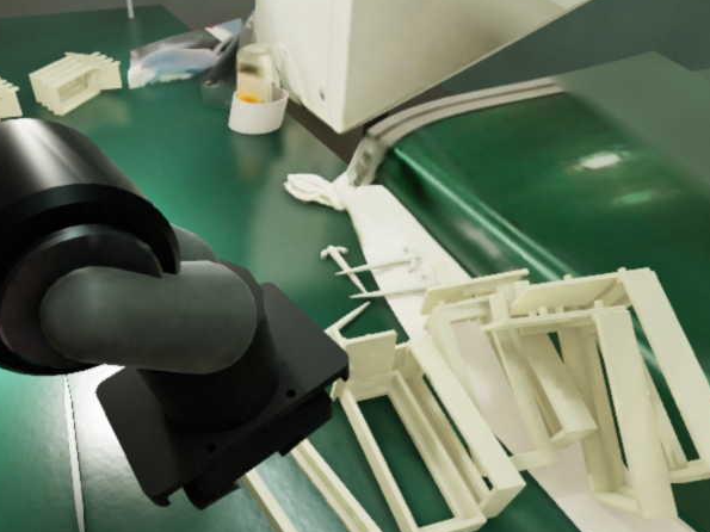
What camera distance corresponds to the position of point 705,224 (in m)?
0.471

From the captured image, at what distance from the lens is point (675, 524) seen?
1.146ft

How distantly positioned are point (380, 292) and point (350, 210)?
6.34 inches

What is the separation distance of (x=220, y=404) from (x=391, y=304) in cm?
31.8

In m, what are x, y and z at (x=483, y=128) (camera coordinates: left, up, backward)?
(-0.115, 0.139, -0.577)

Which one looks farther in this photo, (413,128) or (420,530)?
(413,128)

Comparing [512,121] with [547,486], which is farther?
[512,121]

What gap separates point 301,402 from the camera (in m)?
0.198

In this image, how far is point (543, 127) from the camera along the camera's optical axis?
0.585 m

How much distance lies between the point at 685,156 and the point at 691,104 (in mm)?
113

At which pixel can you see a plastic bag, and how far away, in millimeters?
[183, 49], 965 millimeters

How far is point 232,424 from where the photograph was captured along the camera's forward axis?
0.180 meters

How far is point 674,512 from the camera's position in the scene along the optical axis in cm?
31.4

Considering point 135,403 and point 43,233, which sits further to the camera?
point 135,403

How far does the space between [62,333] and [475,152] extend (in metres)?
0.502

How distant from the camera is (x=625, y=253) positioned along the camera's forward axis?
1.431 feet

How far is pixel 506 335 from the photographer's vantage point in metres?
0.384

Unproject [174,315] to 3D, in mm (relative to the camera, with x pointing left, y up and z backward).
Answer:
(48, -13, -115)
